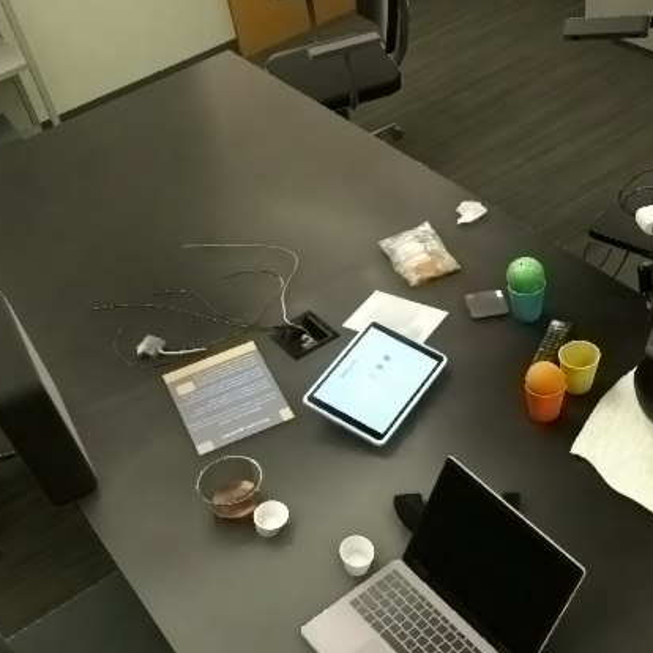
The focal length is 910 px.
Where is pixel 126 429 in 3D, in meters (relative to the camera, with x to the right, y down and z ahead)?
(-0.411, 0.223, 1.898)

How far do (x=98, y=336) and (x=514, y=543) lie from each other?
118.8 cm

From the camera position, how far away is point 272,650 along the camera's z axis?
4.726 feet

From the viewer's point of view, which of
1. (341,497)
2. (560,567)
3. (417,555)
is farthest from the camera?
(341,497)

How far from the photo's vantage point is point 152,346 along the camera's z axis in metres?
2.07

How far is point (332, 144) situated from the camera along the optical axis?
2634 millimetres

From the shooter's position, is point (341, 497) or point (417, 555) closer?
point (417, 555)

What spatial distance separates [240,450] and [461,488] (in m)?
0.54

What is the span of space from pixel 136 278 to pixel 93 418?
0.48 meters

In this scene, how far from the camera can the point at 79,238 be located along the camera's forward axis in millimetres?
2479

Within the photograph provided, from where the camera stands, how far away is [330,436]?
5.858 feet

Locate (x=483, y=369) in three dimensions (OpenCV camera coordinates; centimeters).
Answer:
(32.5, 9.6, 185.4)

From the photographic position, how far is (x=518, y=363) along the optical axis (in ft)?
6.07

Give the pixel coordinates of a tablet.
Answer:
(396, 365)

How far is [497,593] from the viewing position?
1360 millimetres

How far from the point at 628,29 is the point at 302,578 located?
125.8cm

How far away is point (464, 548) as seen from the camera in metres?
1.42
